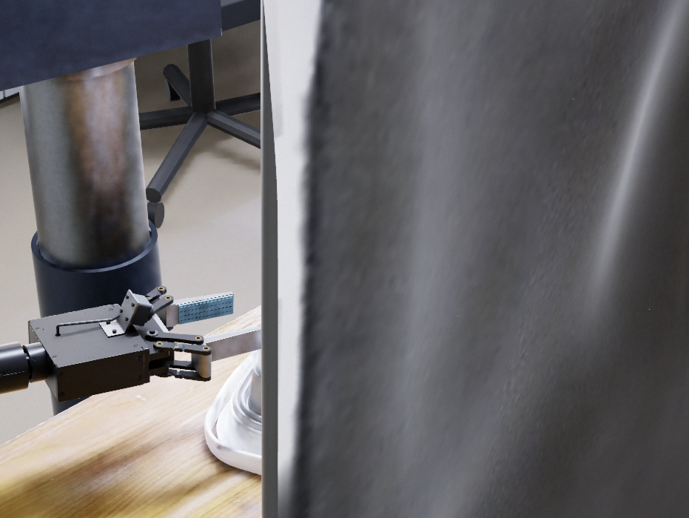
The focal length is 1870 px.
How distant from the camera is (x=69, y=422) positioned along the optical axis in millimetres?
1969

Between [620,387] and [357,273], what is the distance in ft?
1.44

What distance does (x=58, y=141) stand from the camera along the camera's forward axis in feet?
7.18

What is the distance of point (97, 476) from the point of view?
6.206 ft

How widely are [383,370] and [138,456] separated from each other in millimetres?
1042

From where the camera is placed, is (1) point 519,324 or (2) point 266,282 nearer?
(2) point 266,282

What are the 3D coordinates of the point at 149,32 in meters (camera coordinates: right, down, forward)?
(-0.221, -0.257, 2.138)

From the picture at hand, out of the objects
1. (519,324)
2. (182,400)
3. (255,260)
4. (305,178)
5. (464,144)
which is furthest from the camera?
(255,260)

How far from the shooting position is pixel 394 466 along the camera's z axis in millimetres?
970

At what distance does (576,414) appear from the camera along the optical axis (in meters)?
1.20

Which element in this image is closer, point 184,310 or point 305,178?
point 305,178

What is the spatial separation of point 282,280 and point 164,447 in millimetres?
1148

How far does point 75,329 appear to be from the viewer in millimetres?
1833

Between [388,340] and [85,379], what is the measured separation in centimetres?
93.2

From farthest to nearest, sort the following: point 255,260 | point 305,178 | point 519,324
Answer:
point 255,260 → point 519,324 → point 305,178

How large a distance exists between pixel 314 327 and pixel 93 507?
105.7cm

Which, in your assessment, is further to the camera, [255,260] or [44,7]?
[255,260]

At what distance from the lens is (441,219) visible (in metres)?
0.92

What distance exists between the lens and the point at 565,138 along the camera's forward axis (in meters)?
1.03

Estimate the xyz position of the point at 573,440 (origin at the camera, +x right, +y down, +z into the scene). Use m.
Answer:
(0.149, 0.118, 1.212)

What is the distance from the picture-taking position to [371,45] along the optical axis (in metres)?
0.79

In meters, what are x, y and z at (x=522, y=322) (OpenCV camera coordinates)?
(0.103, 0.037, 1.080)

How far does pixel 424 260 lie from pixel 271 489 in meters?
0.14
